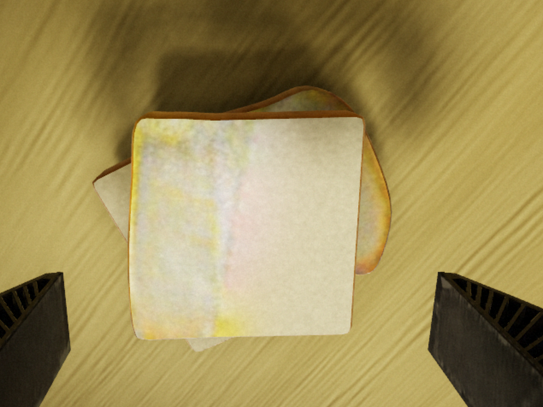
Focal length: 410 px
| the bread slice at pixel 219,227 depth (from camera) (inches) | 6.4 |
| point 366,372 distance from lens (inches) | 9.8 |
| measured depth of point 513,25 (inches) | 7.6 |
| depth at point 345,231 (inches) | 6.6 |
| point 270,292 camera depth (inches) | 6.9 |
